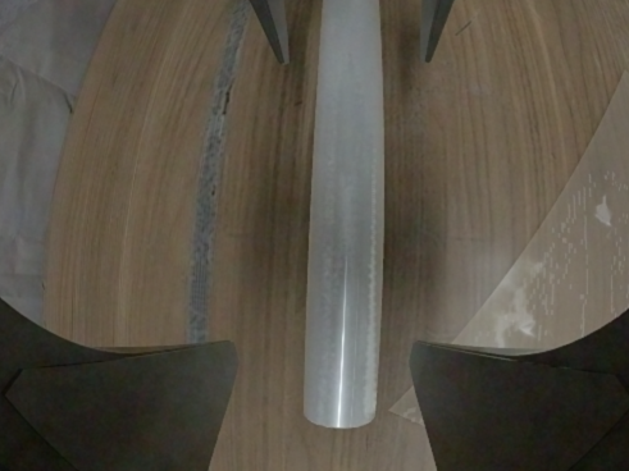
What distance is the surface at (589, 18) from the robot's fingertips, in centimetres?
Approximately 31.3cm.

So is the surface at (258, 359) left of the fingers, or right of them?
The answer is left.

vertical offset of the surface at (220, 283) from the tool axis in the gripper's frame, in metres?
For the arm to point straight at the surface at (220, 283), its up/down shift in the gripper's frame is 0.049m down.

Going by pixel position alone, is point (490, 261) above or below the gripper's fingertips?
In the photo, point (490, 261) is above the gripper's fingertips.

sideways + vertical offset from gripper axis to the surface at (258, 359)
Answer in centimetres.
To line the gripper up with the surface at (258, 359) in its own frame, it should move 4.7cm left and 8.6cm down.

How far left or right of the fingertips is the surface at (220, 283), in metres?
0.075m left to line up with the surface at (220, 283).

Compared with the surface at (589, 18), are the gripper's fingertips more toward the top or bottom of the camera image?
The gripper's fingertips are closer to the bottom edge than the surface at (589, 18).

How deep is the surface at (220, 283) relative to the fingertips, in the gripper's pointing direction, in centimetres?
10.7cm more.

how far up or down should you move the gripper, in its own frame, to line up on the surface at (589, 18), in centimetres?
The gripper's vertical error to the surface at (589, 18), expressed in its own frame, is 16.5cm up.

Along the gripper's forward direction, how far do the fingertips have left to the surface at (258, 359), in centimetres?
7.1cm along the approach axis.

